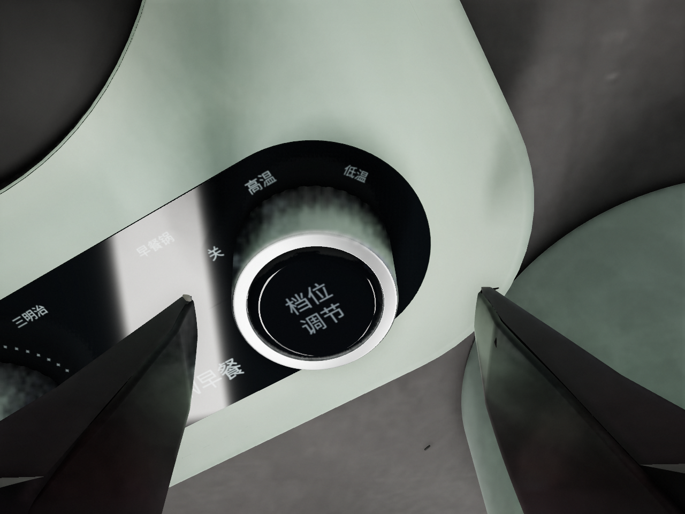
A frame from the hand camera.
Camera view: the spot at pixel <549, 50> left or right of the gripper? Confirmed: right.
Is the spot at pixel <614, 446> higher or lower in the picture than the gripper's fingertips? The spot at pixel <614, 446> is lower in the picture.
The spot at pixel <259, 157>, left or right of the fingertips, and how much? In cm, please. Estimate: 1.4 cm left.
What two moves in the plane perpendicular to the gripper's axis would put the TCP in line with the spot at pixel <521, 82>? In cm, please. Shift 5.3 cm right and 2.5 cm up.
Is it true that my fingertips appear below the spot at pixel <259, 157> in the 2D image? Yes.
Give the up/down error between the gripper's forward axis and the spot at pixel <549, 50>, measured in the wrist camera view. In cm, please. The spot at pixel <549, 50> is 3.4 cm up.
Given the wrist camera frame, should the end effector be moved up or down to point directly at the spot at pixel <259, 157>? Move up in the image.
